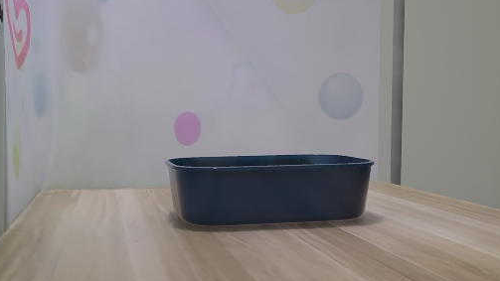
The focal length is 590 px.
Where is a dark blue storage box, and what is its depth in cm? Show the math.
Position in the image: (255, 192)
Edge pixels: (170, 192), (368, 187)
Size in pixels = sqrt((368 - 170)^2 + (192 - 187)^2) = 198 px
Real size ≈ 22.5 cm
Depth = focal length * real size / size in pixels = 590 * 22.5 / 198 = 67.0 cm
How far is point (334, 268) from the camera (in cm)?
47.6
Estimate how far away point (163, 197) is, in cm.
90.0
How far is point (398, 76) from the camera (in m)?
1.127
